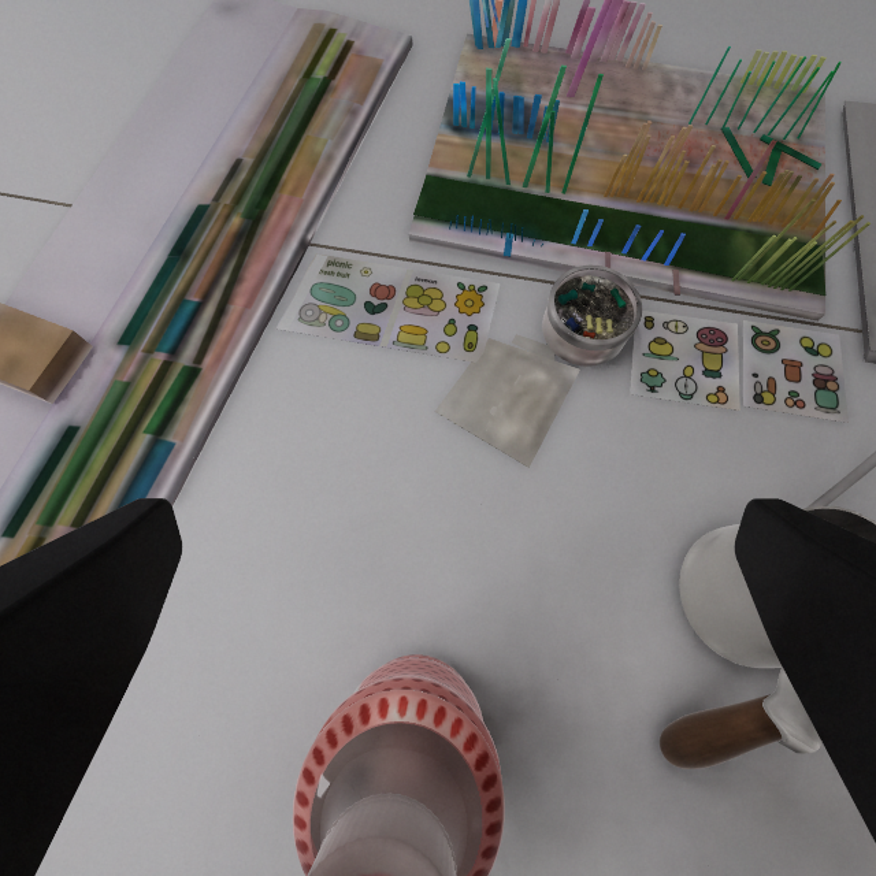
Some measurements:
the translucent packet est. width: 7 centimetres
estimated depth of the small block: 36 centimetres
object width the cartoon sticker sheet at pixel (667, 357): 7 centimetres
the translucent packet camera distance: 37 centimetres
